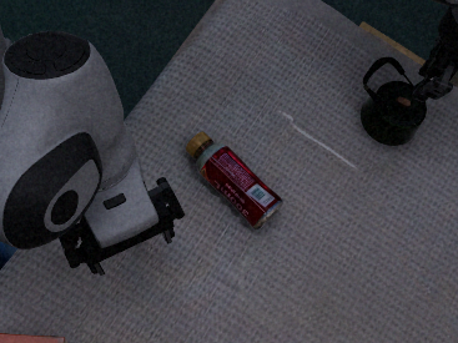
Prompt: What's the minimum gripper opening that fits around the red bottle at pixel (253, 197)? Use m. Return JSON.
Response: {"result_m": 0.054}

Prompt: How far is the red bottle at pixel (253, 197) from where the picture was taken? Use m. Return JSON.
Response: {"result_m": 0.911}

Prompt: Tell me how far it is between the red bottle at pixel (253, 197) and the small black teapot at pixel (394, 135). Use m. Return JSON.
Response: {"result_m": 0.265}

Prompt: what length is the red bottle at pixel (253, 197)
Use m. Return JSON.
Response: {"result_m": 0.148}

